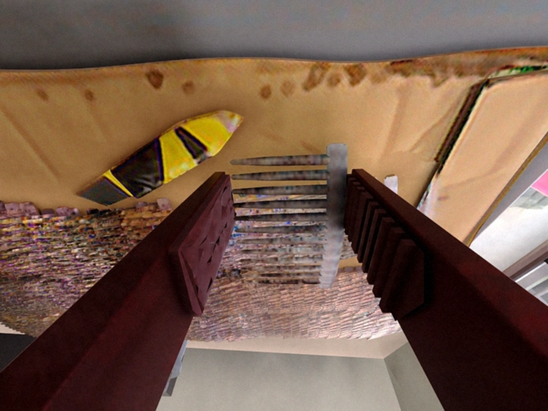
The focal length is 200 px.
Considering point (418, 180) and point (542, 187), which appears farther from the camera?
point (542, 187)

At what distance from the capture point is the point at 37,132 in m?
0.099

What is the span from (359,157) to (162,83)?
100 millimetres

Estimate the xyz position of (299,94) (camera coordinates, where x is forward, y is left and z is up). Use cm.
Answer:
(8.9, -1.2, 4.9)

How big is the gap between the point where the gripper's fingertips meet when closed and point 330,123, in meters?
0.046

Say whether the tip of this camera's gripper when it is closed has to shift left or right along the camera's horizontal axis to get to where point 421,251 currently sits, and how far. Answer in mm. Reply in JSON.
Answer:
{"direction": "right", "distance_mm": 21}

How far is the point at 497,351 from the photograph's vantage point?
0.080 ft

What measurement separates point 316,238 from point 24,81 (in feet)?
0.461

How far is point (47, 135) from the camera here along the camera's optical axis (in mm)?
100

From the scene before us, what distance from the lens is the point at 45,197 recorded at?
12.5 cm

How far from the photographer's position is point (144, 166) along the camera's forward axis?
106 mm

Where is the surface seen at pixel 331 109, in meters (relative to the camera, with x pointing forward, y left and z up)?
(0.092, -0.027, 0.045)

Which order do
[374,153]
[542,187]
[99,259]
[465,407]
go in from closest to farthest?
[465,407]
[374,153]
[99,259]
[542,187]

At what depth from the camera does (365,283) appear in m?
0.161

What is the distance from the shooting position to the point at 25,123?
9.6cm

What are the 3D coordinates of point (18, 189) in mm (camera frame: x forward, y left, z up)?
(121, 155, 10)

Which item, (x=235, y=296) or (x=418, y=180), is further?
(x=235, y=296)

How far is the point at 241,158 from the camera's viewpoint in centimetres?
10.7

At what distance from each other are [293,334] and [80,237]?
21.0 centimetres

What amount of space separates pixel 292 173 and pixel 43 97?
0.385 feet

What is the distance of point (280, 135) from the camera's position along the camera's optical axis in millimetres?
99

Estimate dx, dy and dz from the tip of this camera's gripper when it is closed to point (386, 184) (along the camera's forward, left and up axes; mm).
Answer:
(33, -58, 9)

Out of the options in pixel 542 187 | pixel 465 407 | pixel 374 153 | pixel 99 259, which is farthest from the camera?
pixel 542 187

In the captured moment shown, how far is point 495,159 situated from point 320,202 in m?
0.102

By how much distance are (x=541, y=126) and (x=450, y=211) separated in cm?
5.2

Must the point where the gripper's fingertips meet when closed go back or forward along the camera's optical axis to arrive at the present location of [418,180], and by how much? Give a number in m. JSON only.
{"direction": "forward", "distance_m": 0.036}
